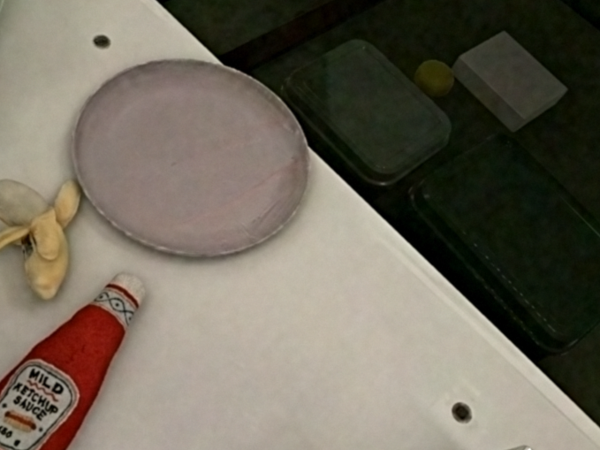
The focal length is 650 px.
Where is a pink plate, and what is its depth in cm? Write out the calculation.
Position in the image: (178, 138)
Edges: (71, 157), (310, 157)
Size in the image = 310 − 71 = 239 px
Actual size ≈ 27.3 cm
Distance = focal length × actual size ÷ size in the image = 650 × 27.3 ÷ 239 = 74.2 cm
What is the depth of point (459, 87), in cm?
173.4
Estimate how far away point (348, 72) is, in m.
1.463
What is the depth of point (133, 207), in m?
0.700
